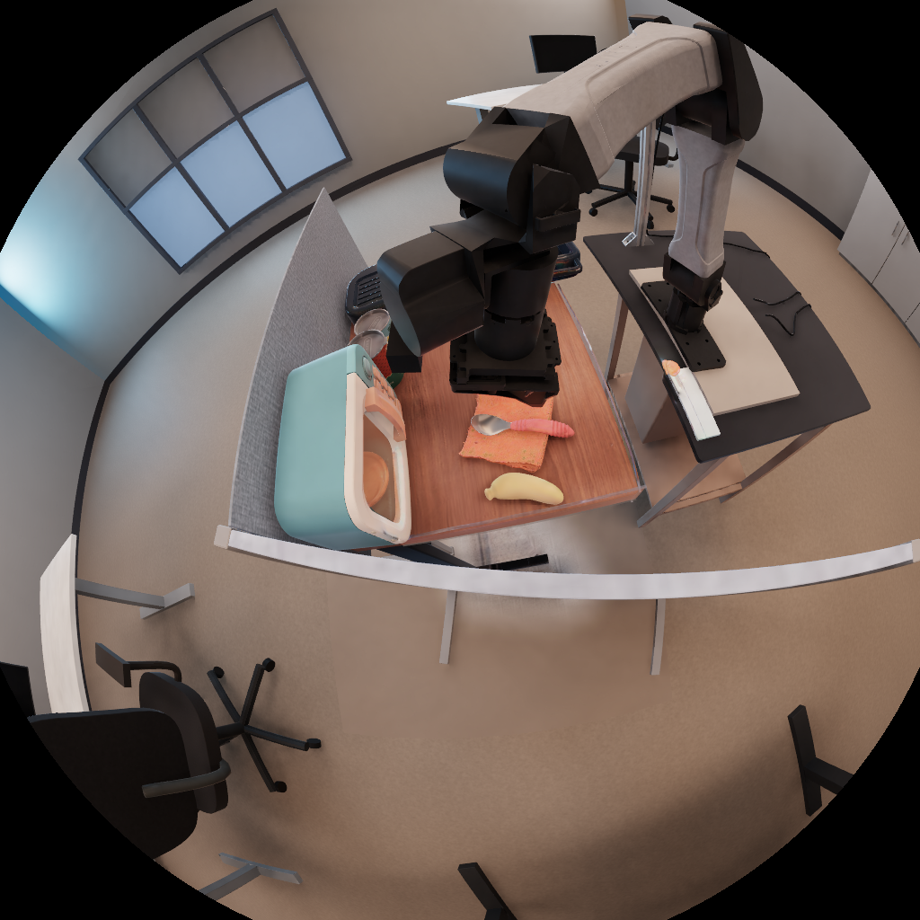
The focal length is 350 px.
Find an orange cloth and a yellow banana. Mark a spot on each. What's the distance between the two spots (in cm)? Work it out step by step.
Orange cloth: at (524, 453), depth ≈ 43.5 cm
Yellow banana: at (507, 482), depth ≈ 40.3 cm
Difference in the image plane ≈ 4.4 cm
Depth difference = 43.5 - 40.3 = 3.2 cm
Total distance = √(difference in the image plane² + depth difference²) = √(4.4² + 3.2²) = 5.4 cm
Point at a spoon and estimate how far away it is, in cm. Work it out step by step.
Position in the image: (494, 427)
Opposite edges: (471, 424), (571, 427)
Size in pixels = √((571 - 471)² + (427 - 424)²) = 100 px
Actual size ≈ 13.1 cm
Depth = focal length × actual size / size in pixels = 350 × 13.1 / 100 = 45.9 cm
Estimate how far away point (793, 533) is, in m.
0.838
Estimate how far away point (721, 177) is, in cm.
19.0
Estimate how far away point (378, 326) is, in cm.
53.6
